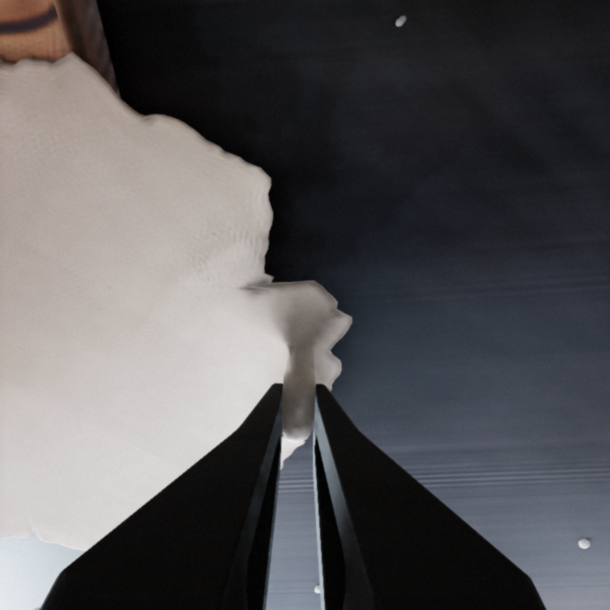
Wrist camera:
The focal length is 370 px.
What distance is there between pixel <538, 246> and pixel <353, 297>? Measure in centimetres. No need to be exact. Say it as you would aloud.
seven centimetres
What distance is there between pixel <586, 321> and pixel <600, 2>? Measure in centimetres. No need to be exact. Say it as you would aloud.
eleven centimetres
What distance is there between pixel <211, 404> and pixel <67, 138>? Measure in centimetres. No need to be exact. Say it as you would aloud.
ten centimetres
